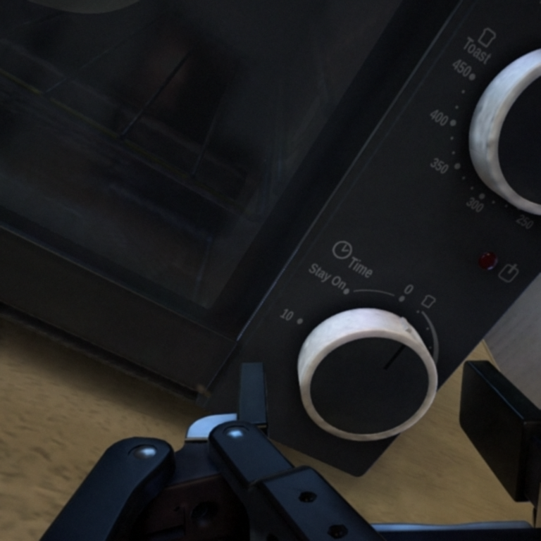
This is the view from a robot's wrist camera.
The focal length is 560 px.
> I need the actual distance from point (338, 248) to point (132, 311), not the on-screen one.
~6.7 centimetres
> Say whether point (291, 301) sits closer to the lens than point (294, 499) does. Write 1 for yes and 0 for no.
0
> Find the depth of point (287, 439).
~20.1 centimetres
> What distance separates point (132, 311) from the camera?
~17.6 centimetres
